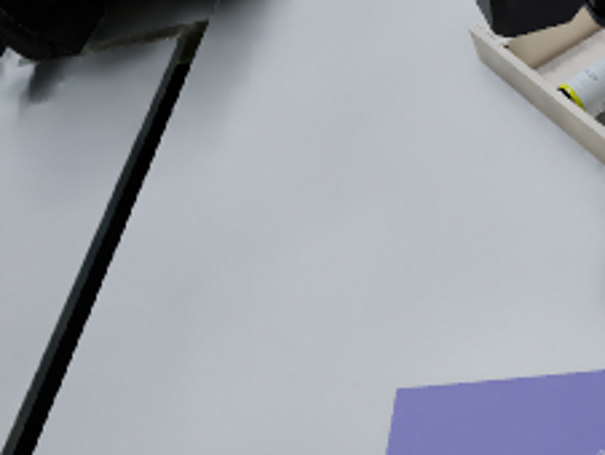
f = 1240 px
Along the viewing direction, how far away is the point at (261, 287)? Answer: 66.4 cm
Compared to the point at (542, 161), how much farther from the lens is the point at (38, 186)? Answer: 16.1 cm
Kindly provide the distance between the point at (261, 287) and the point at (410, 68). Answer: 18.1 cm
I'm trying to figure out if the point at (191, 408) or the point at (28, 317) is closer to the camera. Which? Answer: The point at (191, 408)
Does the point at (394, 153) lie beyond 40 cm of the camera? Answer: Yes
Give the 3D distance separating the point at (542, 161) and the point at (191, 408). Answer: 22.2 cm
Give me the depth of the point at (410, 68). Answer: 75.6 cm
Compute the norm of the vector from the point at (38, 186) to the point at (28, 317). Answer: 12.1 cm
